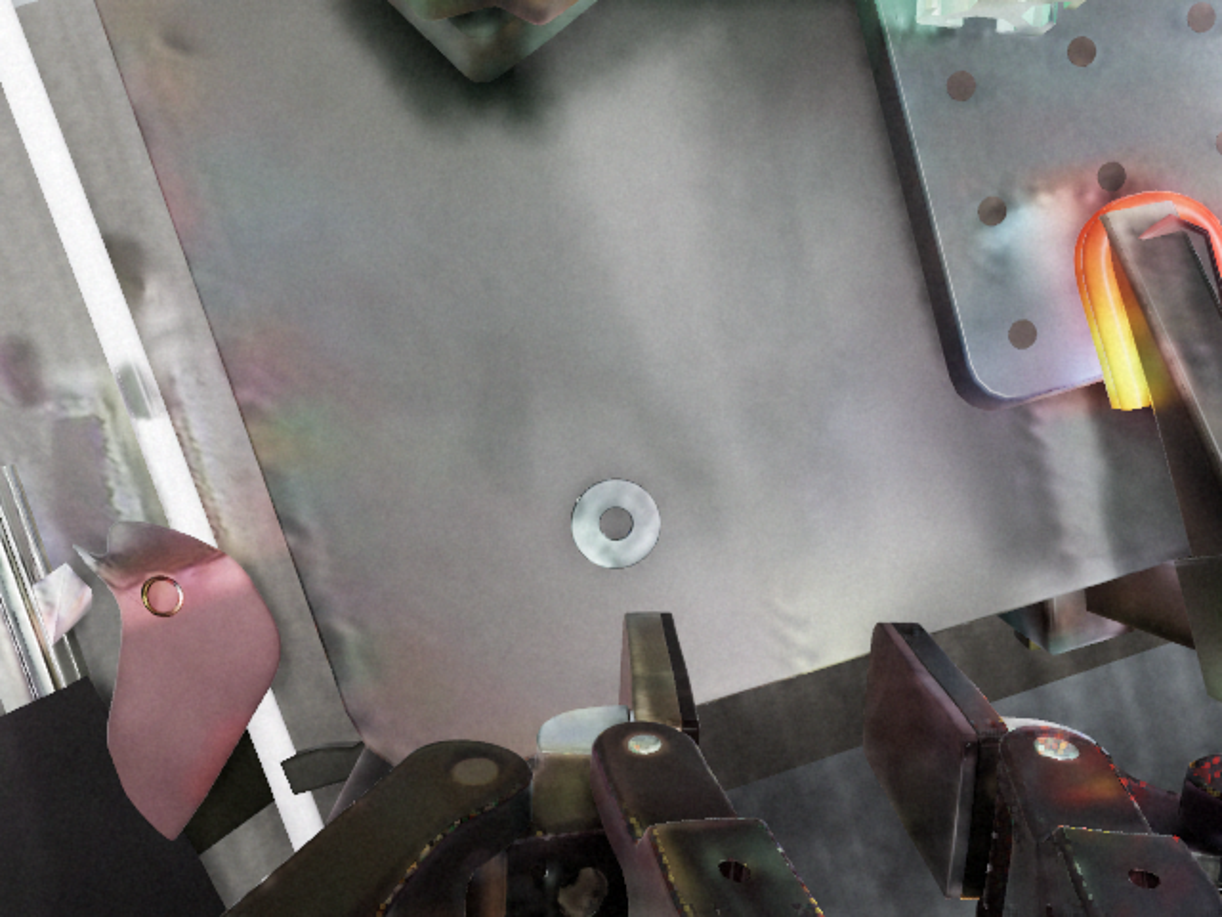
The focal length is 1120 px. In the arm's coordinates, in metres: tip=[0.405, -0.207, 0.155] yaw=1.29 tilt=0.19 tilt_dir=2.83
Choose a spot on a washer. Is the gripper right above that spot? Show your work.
Washer: at (636, 509)
Going straight down, the gripper lands at: (703, 592)
Error right in the image ≈ -0.014 m
Error up in the image ≈ 0.018 m
Image right, in the arm's axes = (cos(yaw), sin(yaw)) = (cos(1.29), sin(1.29)) = (0.277, 0.961)
Image up, in the arm's axes = (-sin(yaw), cos(yaw)) = (-0.961, 0.277)
Move = error right × image right + error up × image up = -0.014 × (0.277, 0.961) + 0.018 × (-0.961, 0.277) = (-0.021, -0.008) m
Goal = tip + move = (0.405, -0.207) + (-0.021, -0.008) = (0.384, -0.215) m
Distance to move = √((-0.021)² + (-0.008)²) = 0.022 m
Lined up (within 0.02 m)? 0.022 ≥ 0.02, so no
